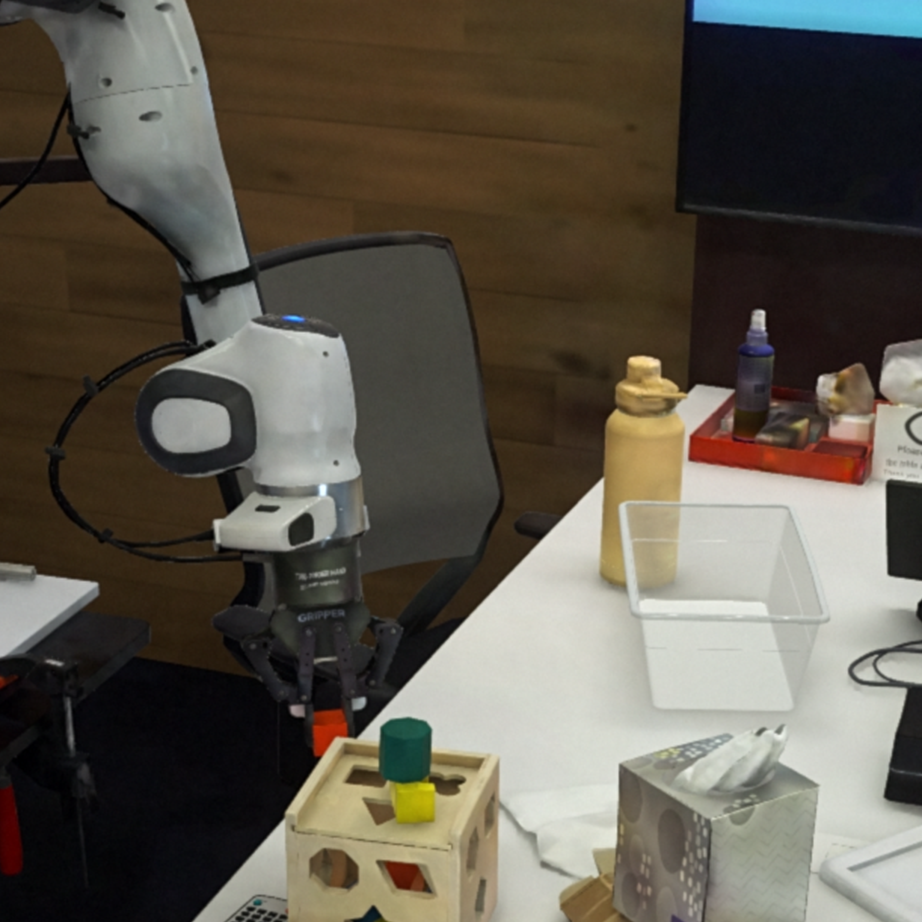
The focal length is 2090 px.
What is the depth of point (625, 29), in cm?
327.5
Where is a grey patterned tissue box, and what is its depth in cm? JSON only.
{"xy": [690, 886], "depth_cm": 157.8}
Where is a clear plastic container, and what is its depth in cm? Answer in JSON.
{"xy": [767, 599], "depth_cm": 240.3}
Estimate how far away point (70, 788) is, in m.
1.765
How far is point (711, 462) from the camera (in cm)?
286.4
